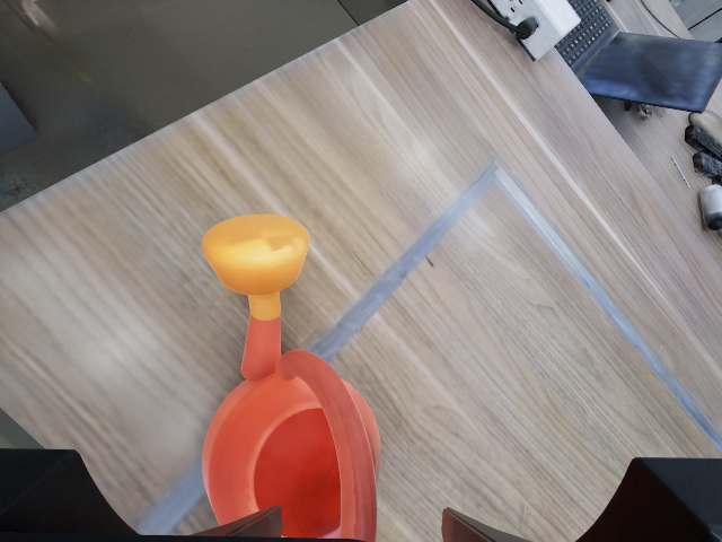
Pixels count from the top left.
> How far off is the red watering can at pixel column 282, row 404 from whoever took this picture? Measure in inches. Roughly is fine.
I'd estimate 8 in.
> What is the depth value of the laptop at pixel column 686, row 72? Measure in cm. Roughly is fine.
62 cm.
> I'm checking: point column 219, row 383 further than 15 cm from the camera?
yes
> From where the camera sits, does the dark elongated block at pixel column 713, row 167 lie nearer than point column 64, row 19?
yes
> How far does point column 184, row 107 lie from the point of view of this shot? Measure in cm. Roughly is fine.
118 cm from the camera.
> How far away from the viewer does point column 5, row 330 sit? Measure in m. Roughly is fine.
Looks like 0.22 m.
